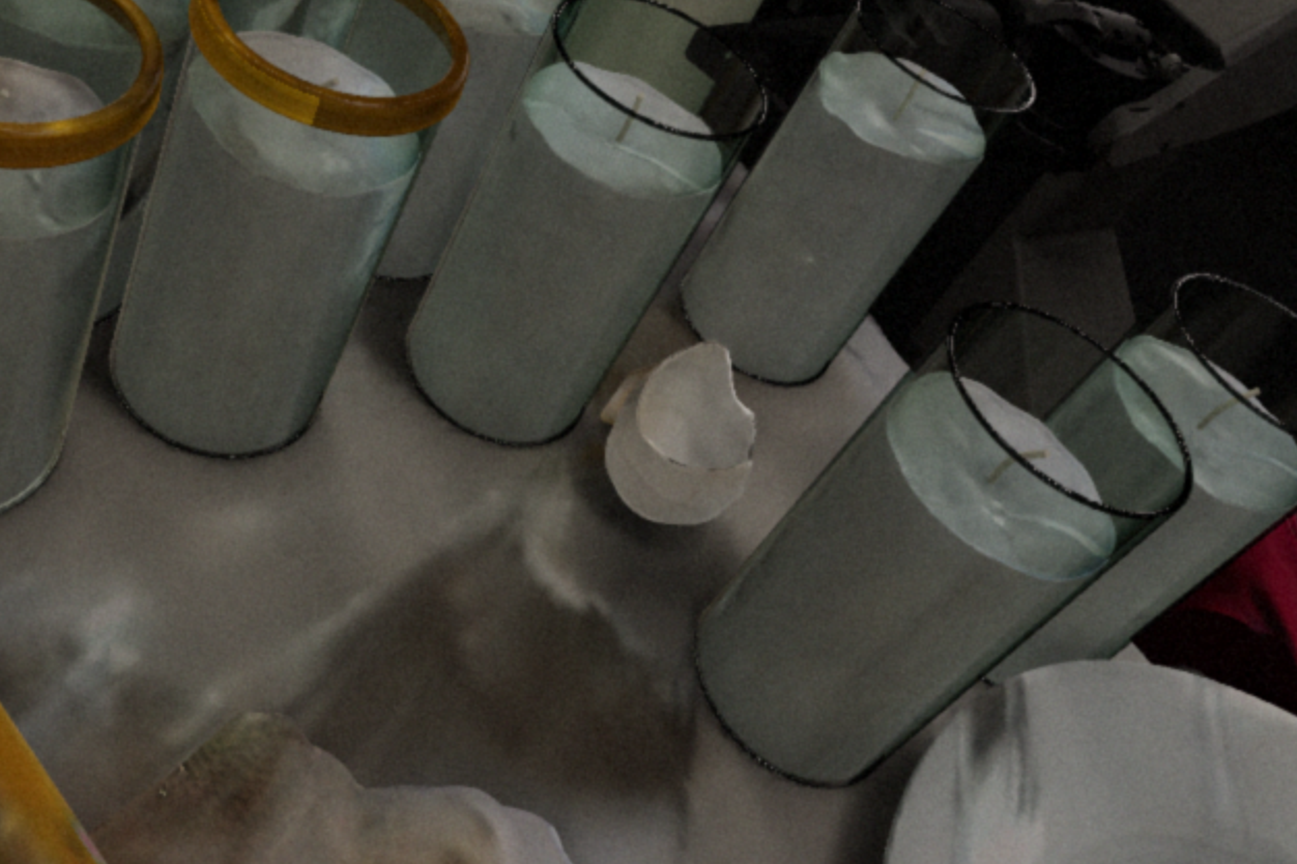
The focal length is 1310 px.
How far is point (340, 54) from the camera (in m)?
0.384
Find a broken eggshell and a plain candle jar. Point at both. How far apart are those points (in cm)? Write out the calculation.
Broken eggshell: pixel (682, 411), depth ≈ 46.3 cm
Plain candle jar: pixel (1016, 461), depth ≈ 30.8 cm
Offset across the image ≈ 5.6 cm
Depth offset = 46.3 - 30.8 = 15.5 cm
Distance = sqrt(offset across the image^2 + depth offset^2) = sqrt(5.6^2 + 15.5^2) = 16.5 cm
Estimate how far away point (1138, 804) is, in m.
0.411
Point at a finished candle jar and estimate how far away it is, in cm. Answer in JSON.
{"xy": [25, 112], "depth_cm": 32.2}
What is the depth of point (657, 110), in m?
0.422
